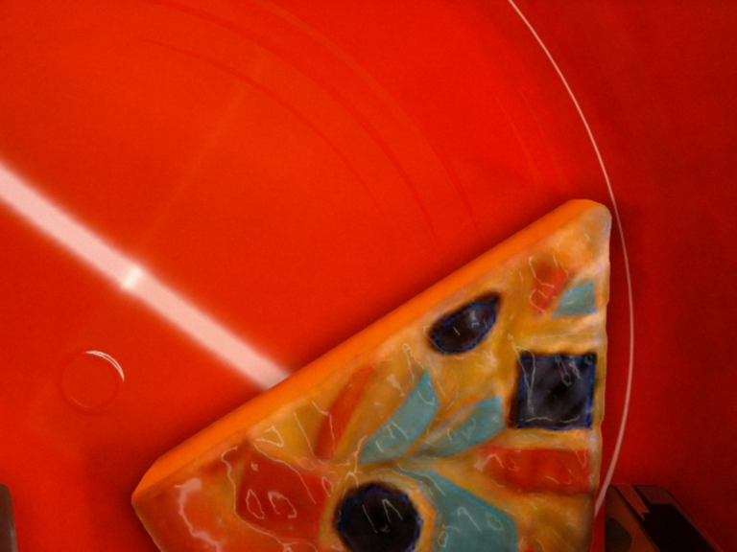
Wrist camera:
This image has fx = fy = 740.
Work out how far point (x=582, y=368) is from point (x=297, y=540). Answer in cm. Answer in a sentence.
Taking depth into account, point (x=582, y=368) and point (x=297, y=540) are 4.0 cm apart.
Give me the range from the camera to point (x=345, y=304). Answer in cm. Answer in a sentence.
The z-distance from the camera to point (x=345, y=304) is 10.1 cm.
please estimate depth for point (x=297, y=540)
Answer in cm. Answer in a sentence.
Relative to the camera, point (x=297, y=540) sits at a depth of 9.1 cm.
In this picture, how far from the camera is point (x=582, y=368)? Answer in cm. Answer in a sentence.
The depth of point (x=582, y=368) is 8.8 cm.
